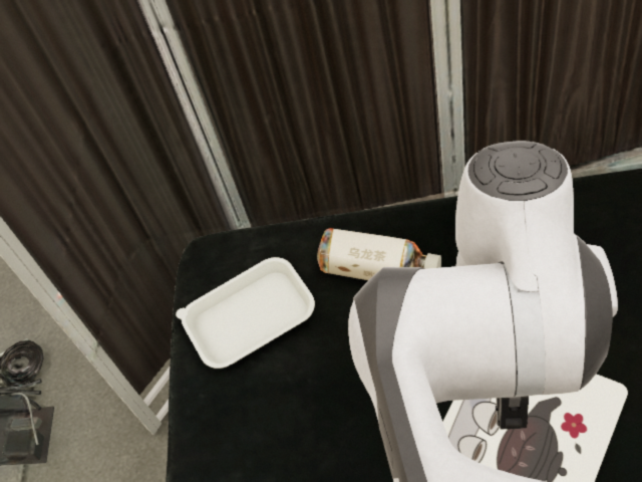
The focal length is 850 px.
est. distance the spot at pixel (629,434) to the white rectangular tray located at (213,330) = 2 feet
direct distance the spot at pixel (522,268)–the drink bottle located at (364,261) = 2 feet
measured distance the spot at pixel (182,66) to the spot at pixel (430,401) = 4 feet
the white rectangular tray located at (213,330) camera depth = 4 feet
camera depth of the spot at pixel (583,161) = 7 feet
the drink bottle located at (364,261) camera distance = 4 feet
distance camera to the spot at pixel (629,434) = 4 feet
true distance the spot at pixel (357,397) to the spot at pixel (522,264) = 2 feet
